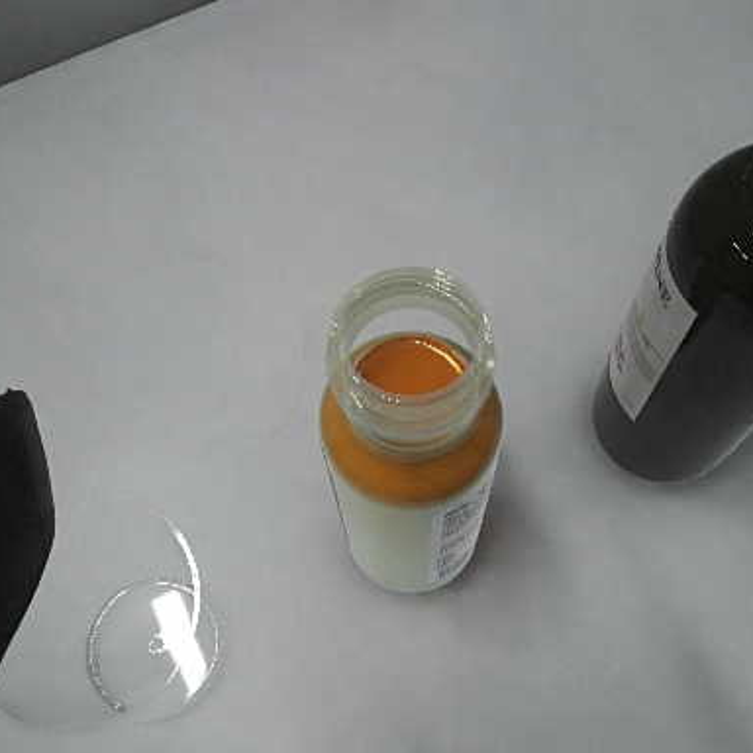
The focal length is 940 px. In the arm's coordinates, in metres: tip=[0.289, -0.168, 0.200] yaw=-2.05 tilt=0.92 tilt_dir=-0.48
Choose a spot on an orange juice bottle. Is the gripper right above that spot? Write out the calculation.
Orange juice bottle: at (393, 416)
Where the gripper would land: (413, 664)
Error right in the image ≈ -0.004 m
Error up in the image ≈ 0.036 m
Image right, in the arm's axes = (cos(yaw), sin(yaw)) = (cos(-2.05), sin(-2.05)) = (-0.461, -0.887)
Image up, in the arm's axes = (-sin(yaw), cos(yaw)) = (0.887, -0.461)
Move = error right · image right + error up · image up = -0.004 · (-0.461, -0.887) + 0.036 · (0.887, -0.461) = (0.034, -0.013) m
Goal = tip + move = (0.289, -0.168) + (0.034, -0.013) = (0.323, -0.181) m
Distance to move = √(0.034² + (-0.013)²) = 0.036 m
Lined up (within 0.02 m)? 0.036 ≥ 0.02, so no
